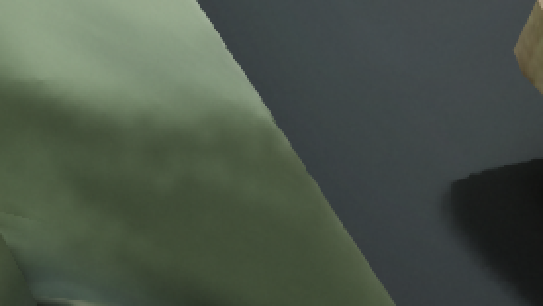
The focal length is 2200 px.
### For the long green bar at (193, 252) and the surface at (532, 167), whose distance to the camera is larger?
the surface at (532, 167)

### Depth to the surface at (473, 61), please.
about 45.6 centimeters

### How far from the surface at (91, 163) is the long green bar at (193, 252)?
about 1.7 centimeters

